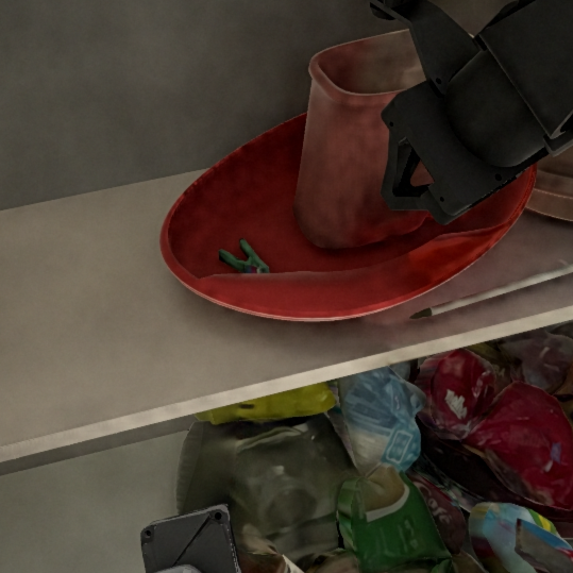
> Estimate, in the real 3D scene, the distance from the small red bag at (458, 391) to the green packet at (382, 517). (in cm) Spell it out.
seventeen centimetres
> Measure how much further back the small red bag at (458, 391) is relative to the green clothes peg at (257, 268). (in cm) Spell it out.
twenty-three centimetres
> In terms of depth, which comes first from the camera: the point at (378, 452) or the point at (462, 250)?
the point at (462, 250)
